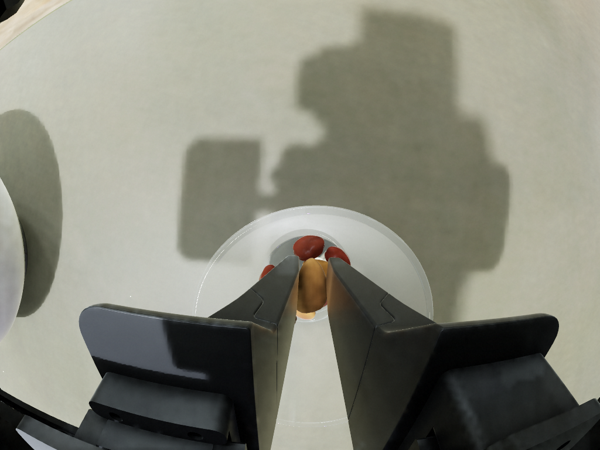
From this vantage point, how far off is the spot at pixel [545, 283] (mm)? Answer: 173 millimetres
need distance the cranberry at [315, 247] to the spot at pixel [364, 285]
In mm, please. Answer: 64 millimetres
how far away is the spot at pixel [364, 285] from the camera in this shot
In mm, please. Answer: 83 millimetres
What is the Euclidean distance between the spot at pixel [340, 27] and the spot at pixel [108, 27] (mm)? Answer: 167 millimetres
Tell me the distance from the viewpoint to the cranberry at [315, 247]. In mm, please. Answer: 145 millimetres
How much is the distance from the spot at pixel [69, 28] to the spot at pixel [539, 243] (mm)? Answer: 397 millimetres
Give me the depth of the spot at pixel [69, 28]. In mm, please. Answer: 155 millimetres
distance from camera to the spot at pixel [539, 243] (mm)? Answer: 171 millimetres
